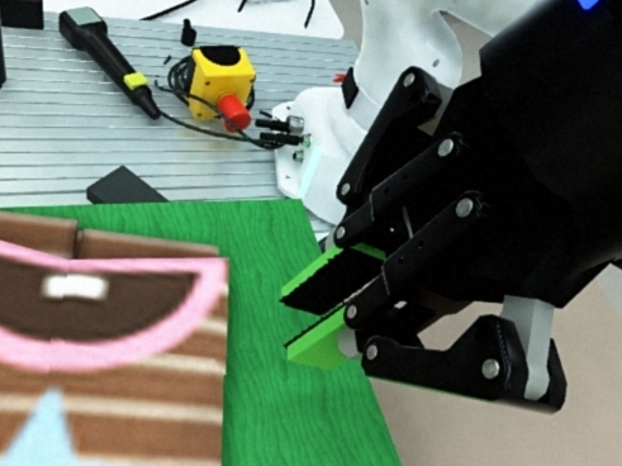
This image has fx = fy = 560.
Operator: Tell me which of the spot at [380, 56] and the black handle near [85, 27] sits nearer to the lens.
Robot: the spot at [380, 56]
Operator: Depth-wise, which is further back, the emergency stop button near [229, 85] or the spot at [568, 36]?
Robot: the emergency stop button near [229, 85]
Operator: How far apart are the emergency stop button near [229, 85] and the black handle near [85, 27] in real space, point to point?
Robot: 20.2 centimetres
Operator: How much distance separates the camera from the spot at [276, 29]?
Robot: 101.1 centimetres
